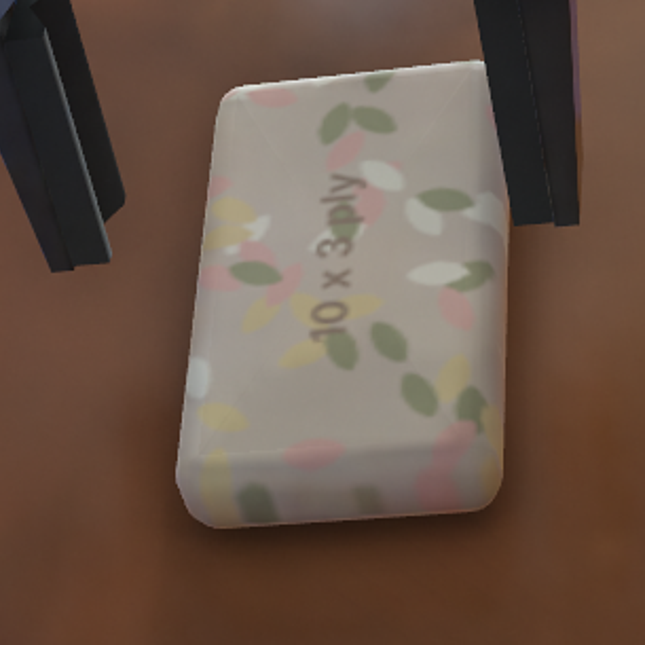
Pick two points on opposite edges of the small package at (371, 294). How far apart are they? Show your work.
True size ≈ 6.1 cm
Edge pixels: (197, 291), (507, 298)
Apparent size = √((507 − 197)² + (298 − 291)²) = 310 px
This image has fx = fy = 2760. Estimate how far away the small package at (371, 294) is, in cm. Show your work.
Distance = focal length × true size / apparent size = 2760 × 6.1 / 310 = 54.3 cm
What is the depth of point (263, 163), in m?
0.56
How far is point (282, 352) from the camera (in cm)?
53.1
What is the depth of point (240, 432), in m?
0.52
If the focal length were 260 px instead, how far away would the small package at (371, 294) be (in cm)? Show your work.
Distance = focal length × true size / apparent size = 260 × 6.1 / 310 = 5.1 cm
